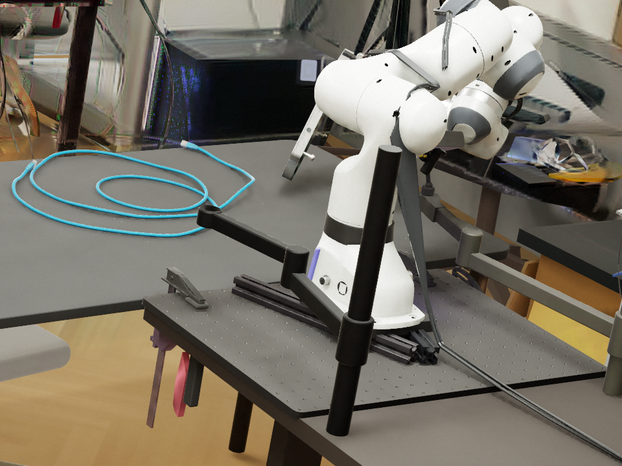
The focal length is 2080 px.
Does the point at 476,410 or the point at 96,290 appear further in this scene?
the point at 96,290

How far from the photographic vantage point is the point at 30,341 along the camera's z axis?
4.056 metres

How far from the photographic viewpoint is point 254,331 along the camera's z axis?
11.230 ft

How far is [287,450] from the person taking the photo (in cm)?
366.1

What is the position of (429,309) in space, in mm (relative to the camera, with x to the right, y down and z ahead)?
(194, 125, 3426)

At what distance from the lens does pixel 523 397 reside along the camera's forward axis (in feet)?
10.895

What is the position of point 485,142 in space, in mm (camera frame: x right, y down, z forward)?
(340, -177, 4059)

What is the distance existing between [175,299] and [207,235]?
39.9 centimetres

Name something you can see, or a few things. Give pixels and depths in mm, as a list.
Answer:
- slotted plate (308, 136): 4089 mm
- blue cable (32, 166): 4062 mm

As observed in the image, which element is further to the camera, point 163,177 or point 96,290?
point 163,177

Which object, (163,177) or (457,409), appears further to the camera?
(163,177)

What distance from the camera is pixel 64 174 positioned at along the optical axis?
13.416ft

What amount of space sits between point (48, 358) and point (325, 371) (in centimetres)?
90.7

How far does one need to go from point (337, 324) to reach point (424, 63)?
55.8cm

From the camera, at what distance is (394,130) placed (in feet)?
10.930

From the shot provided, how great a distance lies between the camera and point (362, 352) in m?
3.063

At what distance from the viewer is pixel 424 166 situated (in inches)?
149.77

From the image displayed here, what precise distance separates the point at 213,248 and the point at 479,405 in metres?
0.724
